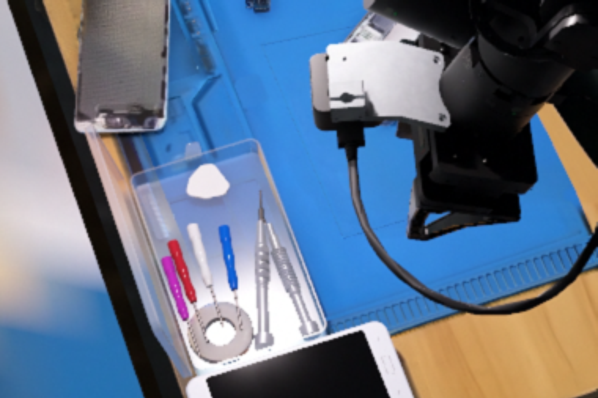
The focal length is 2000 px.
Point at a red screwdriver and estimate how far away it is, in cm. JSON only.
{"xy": [191, 294], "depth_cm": 147.3}
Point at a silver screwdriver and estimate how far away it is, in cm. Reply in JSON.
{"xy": [263, 298], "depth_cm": 146.5}
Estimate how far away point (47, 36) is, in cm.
212.5
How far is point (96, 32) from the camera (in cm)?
160.0
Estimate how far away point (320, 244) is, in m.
1.503
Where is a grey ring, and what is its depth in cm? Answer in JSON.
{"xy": [246, 334], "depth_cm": 145.8}
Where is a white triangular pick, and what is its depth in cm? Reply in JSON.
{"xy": [203, 178], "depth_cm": 152.6}
